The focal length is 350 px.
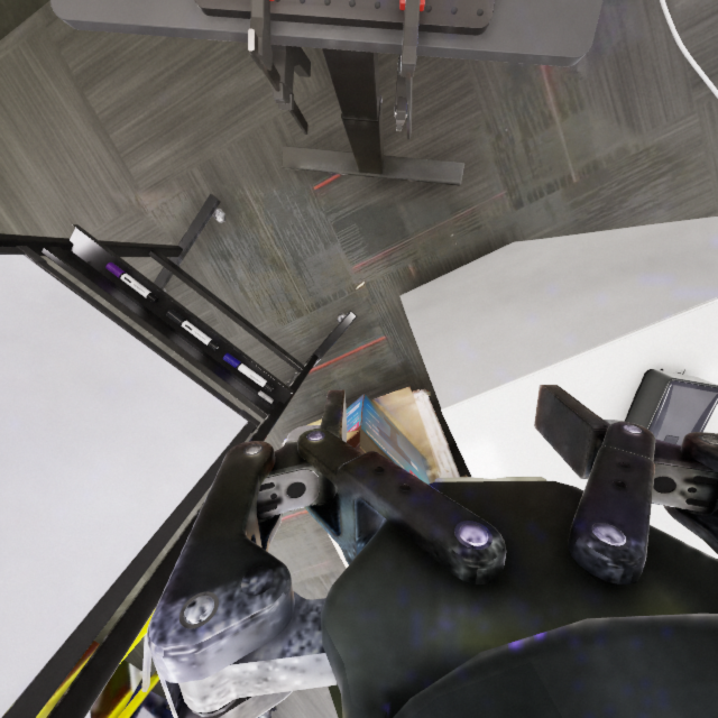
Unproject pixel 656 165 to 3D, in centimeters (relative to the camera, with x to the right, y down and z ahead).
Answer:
(101.0, -65.6, 118.1)

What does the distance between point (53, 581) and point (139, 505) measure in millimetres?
121

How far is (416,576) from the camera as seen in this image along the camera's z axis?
0.07 meters

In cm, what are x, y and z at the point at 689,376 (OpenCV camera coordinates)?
(29.4, 1.5, 31.0)

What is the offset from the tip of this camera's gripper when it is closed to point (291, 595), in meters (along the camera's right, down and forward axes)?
(-0.049, 0.027, -0.103)

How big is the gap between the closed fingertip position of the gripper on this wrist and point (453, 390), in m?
0.22

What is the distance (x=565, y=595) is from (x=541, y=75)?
1546 mm

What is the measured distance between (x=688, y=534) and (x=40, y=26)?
212.7 centimetres

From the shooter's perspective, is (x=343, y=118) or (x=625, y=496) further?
(x=343, y=118)

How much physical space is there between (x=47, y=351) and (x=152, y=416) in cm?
18.8

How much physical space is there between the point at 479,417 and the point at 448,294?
2.029 ft

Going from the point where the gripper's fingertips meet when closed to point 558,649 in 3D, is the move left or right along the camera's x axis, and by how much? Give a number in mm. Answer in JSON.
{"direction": "left", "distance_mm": 17}

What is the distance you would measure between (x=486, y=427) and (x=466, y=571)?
30.6 centimetres

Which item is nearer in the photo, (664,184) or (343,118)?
(343,118)

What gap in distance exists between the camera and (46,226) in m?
1.39

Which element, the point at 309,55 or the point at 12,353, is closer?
the point at 12,353

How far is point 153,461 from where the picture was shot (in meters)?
0.54

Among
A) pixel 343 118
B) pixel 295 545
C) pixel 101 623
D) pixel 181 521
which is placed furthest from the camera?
pixel 295 545

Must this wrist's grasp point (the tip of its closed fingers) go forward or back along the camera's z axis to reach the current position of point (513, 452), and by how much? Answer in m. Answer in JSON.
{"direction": "forward", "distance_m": 0.186}

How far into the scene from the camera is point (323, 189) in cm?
127.7

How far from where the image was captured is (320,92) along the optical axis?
1193 millimetres

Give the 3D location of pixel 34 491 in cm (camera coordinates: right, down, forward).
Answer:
(-37.5, 15.4, 40.3)

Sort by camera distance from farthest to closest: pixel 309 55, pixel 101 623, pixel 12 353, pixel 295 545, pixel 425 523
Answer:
pixel 295 545 → pixel 309 55 → pixel 12 353 → pixel 101 623 → pixel 425 523

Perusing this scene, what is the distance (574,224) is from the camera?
125.0cm

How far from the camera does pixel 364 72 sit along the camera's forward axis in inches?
21.26

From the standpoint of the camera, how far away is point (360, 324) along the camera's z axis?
1.41 m

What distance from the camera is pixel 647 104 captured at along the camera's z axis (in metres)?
1.14
